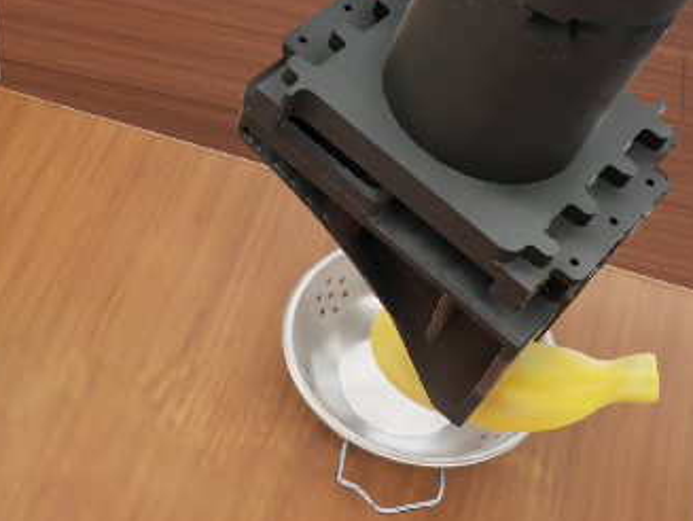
<question>What is the depth value of point 20,198?</question>
<answer>Roughly 49.8 cm.</answer>
<question>Under 25 cm from the camera, point 210,221?</question>
<answer>no</answer>
<question>Does point 75,519 or point 450,130 sit farther from the camera?</question>
<answer>My answer is point 75,519.</answer>
<question>How far does point 450,130 sit from point 20,198?</question>
<answer>I'd say 24.8 cm.</answer>
<question>What's the z-distance of point 227,342 from the camera?</question>
<answer>47.2 cm from the camera.</answer>
<question>Point 691,414 or point 403,373, farther from camera?</question>
<answer>Farther: point 691,414</answer>
